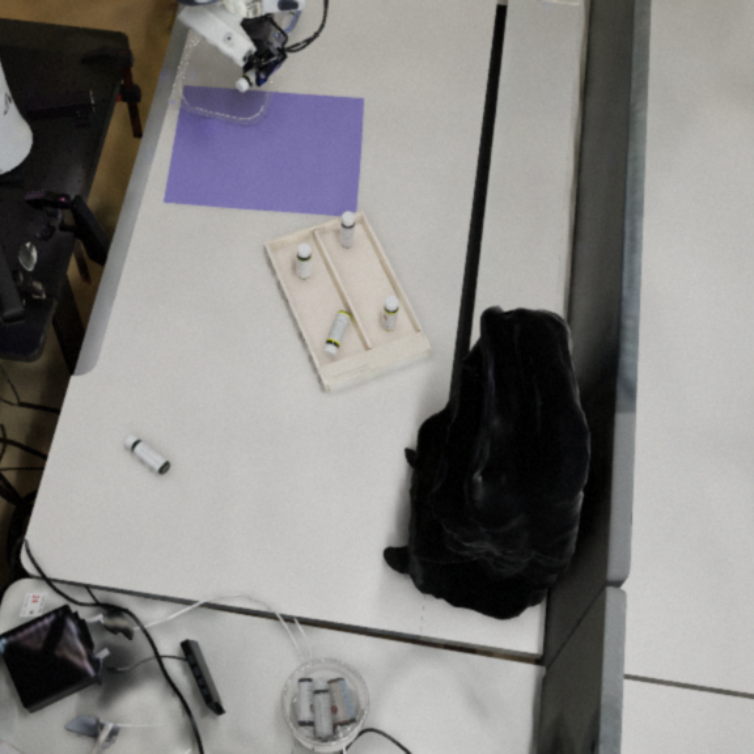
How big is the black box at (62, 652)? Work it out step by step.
True size ~ 11.8 cm
Endpoints: (10, 675), (92, 640)
Size in the image = sqrt((92 - 10)**2 + (675 - 640)**2) = 89 px
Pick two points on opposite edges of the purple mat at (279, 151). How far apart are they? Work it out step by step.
True size ~ 33.2 cm
Endpoints: (172, 144), (361, 157)
Size in the image = sqrt((361 - 172)**2 + (157 - 144)**2) = 189 px
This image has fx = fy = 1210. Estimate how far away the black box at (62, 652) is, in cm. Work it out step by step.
Distance from the camera = focal length * true size / size in the image = 1210 * 11.8 / 89 = 160.4 cm
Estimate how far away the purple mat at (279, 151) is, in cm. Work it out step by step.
Distance from the camera = focal length * true size / size in the image = 1210 * 33.2 / 189 = 212.6 cm
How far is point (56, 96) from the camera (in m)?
2.09
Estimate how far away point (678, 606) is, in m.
1.77
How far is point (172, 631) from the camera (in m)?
1.73
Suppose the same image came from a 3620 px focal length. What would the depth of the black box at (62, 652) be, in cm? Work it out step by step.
Distance from the camera = focal length * true size / size in the image = 3620 * 11.8 / 89 = 480.0 cm
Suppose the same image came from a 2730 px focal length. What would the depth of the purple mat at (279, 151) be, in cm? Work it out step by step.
Distance from the camera = focal length * true size / size in the image = 2730 * 33.2 / 189 = 479.6 cm
